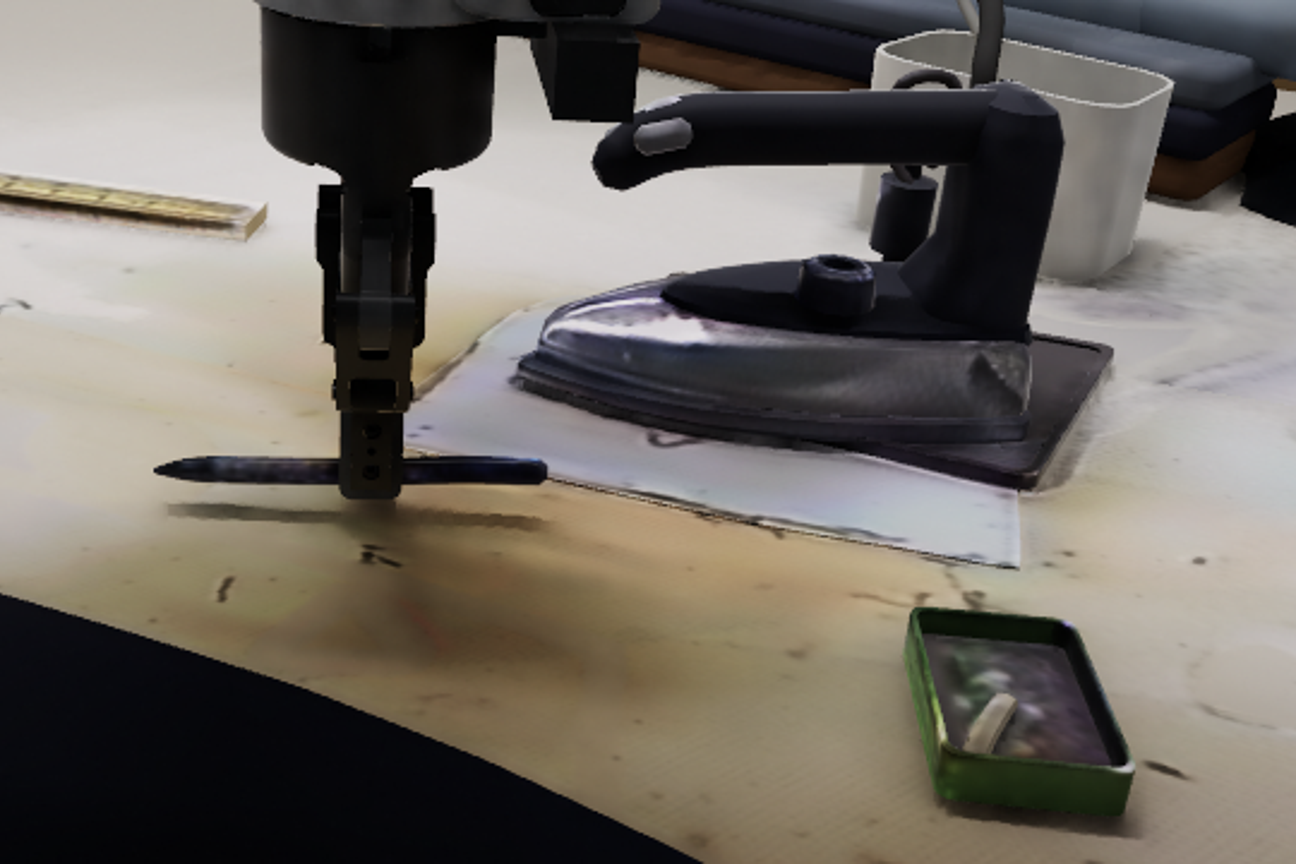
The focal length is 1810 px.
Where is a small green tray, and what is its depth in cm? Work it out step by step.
Pixel: (1050, 788)
Endpoints: (914, 701), (1118, 720)
Span in the image = sqrt((1118 - 914)^2 + (720 - 701)^2) = 205 px
Actual span ≈ 6.1 cm
Distance from the camera = focal length * actual span / span in the image = 1810 * 6.1 / 205 = 53.9 cm
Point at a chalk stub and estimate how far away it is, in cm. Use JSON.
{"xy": [997, 714], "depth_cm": 54.1}
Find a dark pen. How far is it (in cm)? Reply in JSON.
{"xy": [306, 474], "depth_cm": 63.9}
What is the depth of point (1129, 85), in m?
1.00
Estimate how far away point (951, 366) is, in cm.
73.1
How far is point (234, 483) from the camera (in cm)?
64.1
